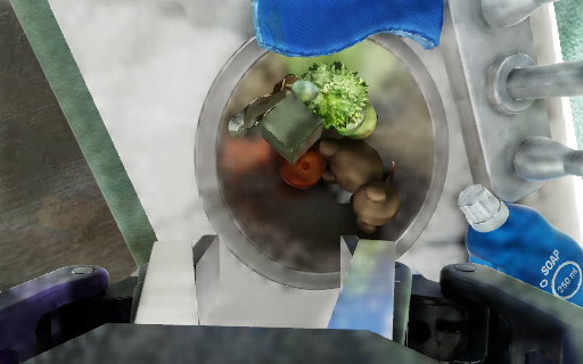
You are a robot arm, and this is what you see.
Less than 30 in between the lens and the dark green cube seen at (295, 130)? Yes
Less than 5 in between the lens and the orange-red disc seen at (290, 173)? No
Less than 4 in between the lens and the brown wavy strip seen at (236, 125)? No
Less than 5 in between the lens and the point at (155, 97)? No
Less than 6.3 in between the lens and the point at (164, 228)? No
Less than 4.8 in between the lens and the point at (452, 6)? No
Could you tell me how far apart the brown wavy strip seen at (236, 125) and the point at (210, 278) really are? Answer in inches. 5.4
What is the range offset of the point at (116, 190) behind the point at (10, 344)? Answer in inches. 20.6
